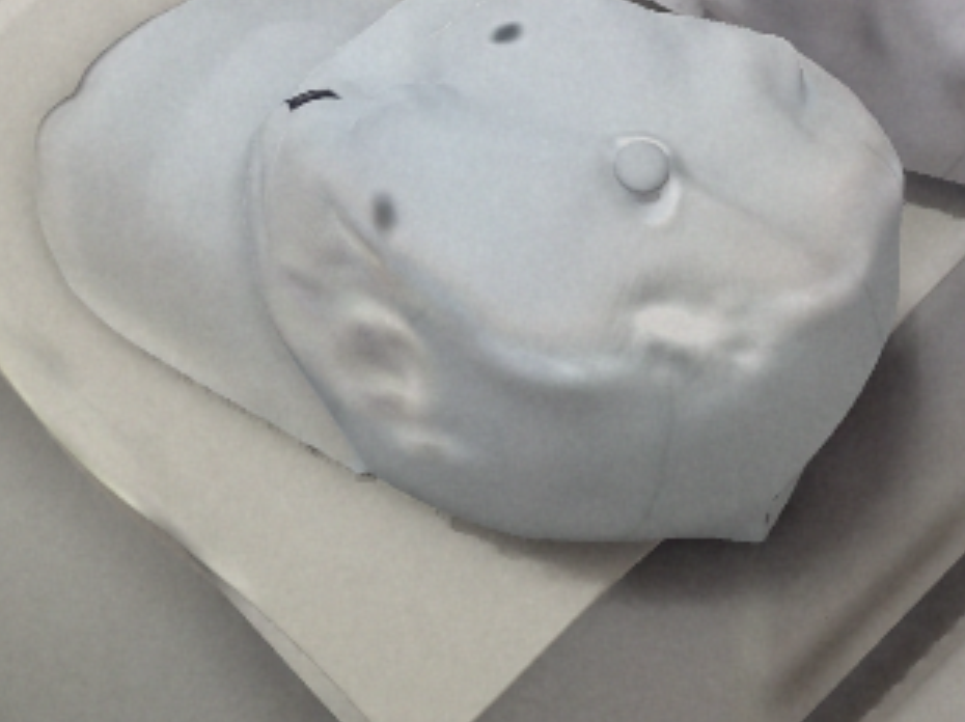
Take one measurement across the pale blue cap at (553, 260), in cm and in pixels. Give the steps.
True size ≈ 27.6 cm
Edges: (41, 124), (881, 348)
Apparent size = √((881 - 41)² + (348 - 124)²) = 869 px
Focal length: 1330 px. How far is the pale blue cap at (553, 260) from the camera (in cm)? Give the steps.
Depth = focal length × true size / apparent size = 1330 × 27.6 / 869 = 42.2 cm
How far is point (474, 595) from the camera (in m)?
0.44
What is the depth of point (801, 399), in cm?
36.8
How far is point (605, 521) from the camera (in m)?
0.41
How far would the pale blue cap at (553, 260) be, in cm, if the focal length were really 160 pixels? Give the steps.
Depth = focal length × true size / apparent size = 160 × 27.6 / 869 = 5.1 cm
